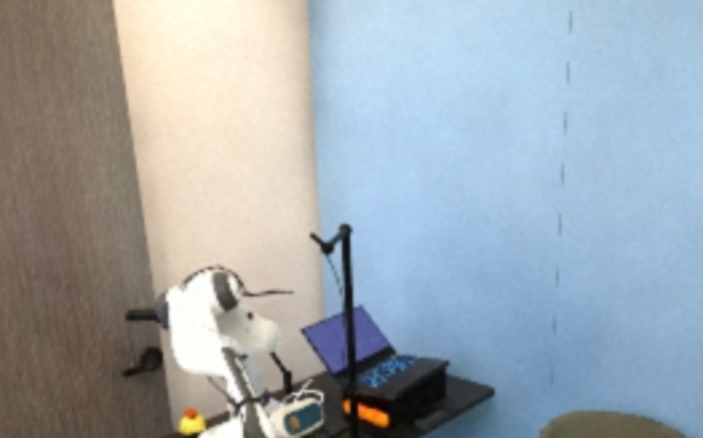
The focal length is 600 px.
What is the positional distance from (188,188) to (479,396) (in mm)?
1348

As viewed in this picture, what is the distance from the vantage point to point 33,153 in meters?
1.789

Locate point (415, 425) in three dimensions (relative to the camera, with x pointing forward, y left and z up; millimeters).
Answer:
(1938, -205, -681)

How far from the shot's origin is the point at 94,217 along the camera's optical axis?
1.918 metres

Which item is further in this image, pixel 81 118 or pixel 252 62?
pixel 252 62

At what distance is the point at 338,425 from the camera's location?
193.3 cm

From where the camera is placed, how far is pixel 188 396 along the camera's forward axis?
2403 millimetres

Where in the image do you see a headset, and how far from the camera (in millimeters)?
(298,415), 1614 millimeters

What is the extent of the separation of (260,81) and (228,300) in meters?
1.328

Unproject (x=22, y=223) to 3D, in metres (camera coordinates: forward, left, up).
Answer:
(1.780, 1.017, -0.010)

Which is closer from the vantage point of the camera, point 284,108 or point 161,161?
point 161,161

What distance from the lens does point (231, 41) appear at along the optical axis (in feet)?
7.986

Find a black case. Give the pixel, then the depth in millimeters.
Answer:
[412, 399], 1979 millimeters

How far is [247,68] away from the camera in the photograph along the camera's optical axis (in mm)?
2494

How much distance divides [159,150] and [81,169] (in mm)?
402

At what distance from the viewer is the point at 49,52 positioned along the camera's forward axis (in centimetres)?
180.3

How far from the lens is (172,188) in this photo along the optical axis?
2295 mm

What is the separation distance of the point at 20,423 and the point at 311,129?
5.488ft
